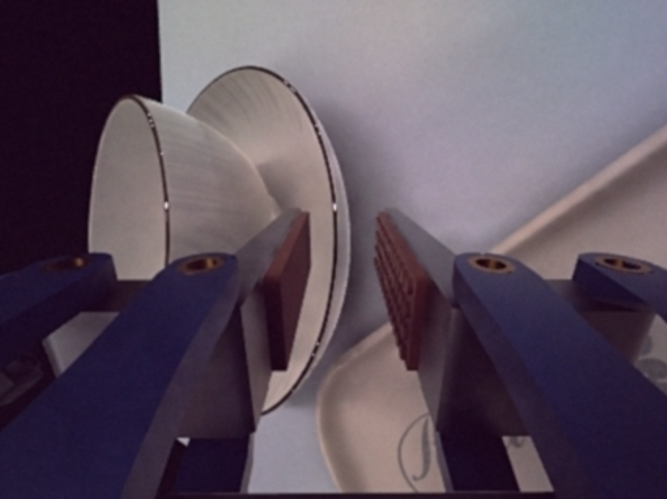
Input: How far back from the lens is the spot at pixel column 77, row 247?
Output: 1056 mm
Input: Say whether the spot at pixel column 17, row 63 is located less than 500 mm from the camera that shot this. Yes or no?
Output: no
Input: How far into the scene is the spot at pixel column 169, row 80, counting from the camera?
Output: 296 mm
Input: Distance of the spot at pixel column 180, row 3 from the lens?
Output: 279 mm
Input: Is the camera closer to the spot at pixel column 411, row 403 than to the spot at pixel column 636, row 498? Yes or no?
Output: no
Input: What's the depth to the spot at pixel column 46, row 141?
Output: 989 mm
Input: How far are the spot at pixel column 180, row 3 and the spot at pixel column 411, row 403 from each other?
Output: 369 mm
